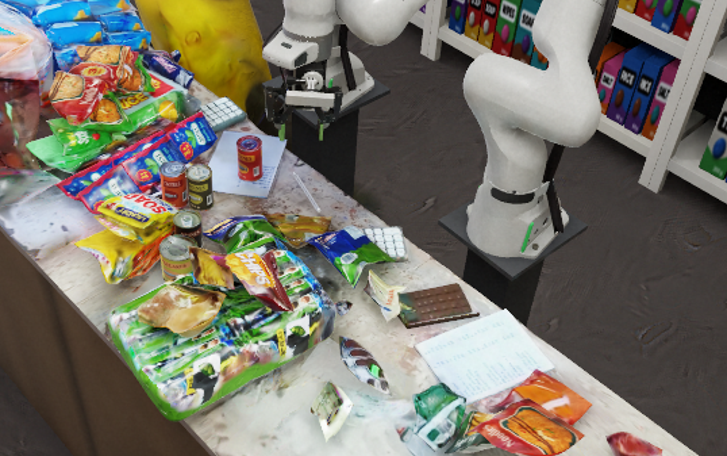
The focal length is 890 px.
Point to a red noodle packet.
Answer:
(534, 421)

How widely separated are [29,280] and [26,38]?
525 mm

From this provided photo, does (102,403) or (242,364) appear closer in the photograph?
(242,364)

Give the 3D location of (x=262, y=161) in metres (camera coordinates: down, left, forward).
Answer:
(-0.146, 0.223, 1.978)

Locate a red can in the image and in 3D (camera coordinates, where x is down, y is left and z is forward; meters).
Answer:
(250, 165), at (-0.132, 0.239, 1.896)

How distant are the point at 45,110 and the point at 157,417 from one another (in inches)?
29.56

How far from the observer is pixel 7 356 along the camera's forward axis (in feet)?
8.521

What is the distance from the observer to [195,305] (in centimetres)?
150.8

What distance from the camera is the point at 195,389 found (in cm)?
144.6

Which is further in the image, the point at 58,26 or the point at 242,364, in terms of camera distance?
the point at 58,26

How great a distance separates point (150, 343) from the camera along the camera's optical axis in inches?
58.90

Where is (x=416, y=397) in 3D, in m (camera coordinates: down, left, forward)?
(0.286, -0.090, 1.517)

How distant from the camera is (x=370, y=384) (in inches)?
58.82

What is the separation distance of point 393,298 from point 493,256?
0.818 feet

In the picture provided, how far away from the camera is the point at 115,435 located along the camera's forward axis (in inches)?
80.83

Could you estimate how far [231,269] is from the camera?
1.534 m

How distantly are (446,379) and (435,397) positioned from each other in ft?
0.235

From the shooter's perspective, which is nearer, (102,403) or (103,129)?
(103,129)

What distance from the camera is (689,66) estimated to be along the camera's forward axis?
10.375 ft
